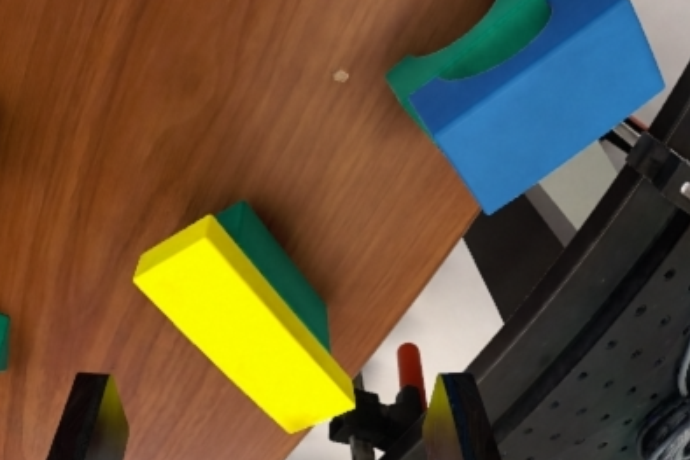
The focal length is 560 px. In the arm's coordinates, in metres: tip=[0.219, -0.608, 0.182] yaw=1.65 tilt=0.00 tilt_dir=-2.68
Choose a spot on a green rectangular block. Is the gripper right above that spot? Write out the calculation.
Green rectangular block: pixel (258, 245)
Spot straight below the gripper: (277, 187)
Gap right in the picture ~ -0.006 m
Gap up in the picture ~ -0.013 m
Picture right, in the arm's axes = (cos(yaw), sin(yaw)) = (cos(1.65), sin(1.65)) = (-0.079, 0.997)
Picture up, in the arm's axes = (-sin(yaw), cos(yaw)) = (-0.997, -0.079)
Move = gap right * picture right + gap up * picture up = -0.006 * (-0.079, 0.997) + (-0.013) * (-0.997, -0.079) = (0.013, -0.005) m
Target = tip + move = (0.219, -0.608) + (0.013, -0.005) = (0.232, -0.613) m
Distance to move = sqrt(0.013**2 + (-0.005)**2) = 0.014 m
Lined up (within 0.02 m)? 0.014 < 0.02, so yes
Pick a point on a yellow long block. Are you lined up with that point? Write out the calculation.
Yellow long block: pixel (244, 319)
Spot straight below the gripper: (277, 187)
Gap right in the picture ~ -0.010 m
Gap up in the picture ~ -0.023 m
Picture right, in the arm's axes = (cos(yaw), sin(yaw)) = (cos(1.65), sin(1.65)) = (-0.079, 0.997)
Picture up, in the arm's axes = (-sin(yaw), cos(yaw)) = (-0.997, -0.079)
Move = gap right * picture right + gap up * picture up = -0.010 * (-0.079, 0.997) + (-0.023) * (-0.997, -0.079) = (0.024, -0.008) m
Target = tip + move = (0.219, -0.608) + (0.024, -0.008) = (0.243, -0.616) m
Distance to move = sqrt(0.024**2 + (-0.008)**2) = 0.025 m
Lined up (within 0.02 m)? 0.025 >= 0.02, so no
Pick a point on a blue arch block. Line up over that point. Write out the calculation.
Blue arch block: pixel (568, 70)
Spot straight below the gripper: (277, 187)
Gap right in the picture ~ 0.068 m
Gap up in the picture ~ 0.063 m
Picture right, in the arm's axes = (cos(yaw), sin(yaw)) = (cos(1.65), sin(1.65)) = (-0.079, 0.997)
Picture up, in the arm's axes = (-sin(yaw), cos(yaw)) = (-0.997, -0.079)
Move = gap right * picture right + gap up * picture up = 0.068 * (-0.079, 0.997) + 0.063 * (-0.997, -0.079) = (-0.068, 0.063) m
Target = tip + move = (0.219, -0.608) + (-0.068, 0.063) = (0.151, -0.545) m
Distance to move = sqrt((-0.068)**2 + 0.063**2) = 0.093 m
Lined up already (within 0.02 m)? 0.093 >= 0.02, so no
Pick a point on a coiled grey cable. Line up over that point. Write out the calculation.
Coiled grey cable: pixel (673, 443)
Spot straight below the gripper: (277, 187)
Gap right in the picture ~ 0.252 m
Gap up in the picture ~ -0.173 m
Picture right, in the arm's axes = (cos(yaw), sin(yaw)) = (cos(1.65), sin(1.65)) = (-0.079, 0.997)
Picture up, in the arm's axes = (-sin(yaw), cos(yaw)) = (-0.997, -0.079)
Move = gap right * picture right + gap up * picture up = 0.252 * (-0.079, 0.997) + (-0.173) * (-0.997, -0.079) = (0.153, 0.265) m
Target = tip + move = (0.219, -0.608) + (0.153, 0.265) = (0.372, -0.343) m
Distance to move = sqrt(0.153**2 + 0.265**2) = 0.306 m
Lined up already (within 0.02 m)? 0.306 >= 0.02, so no
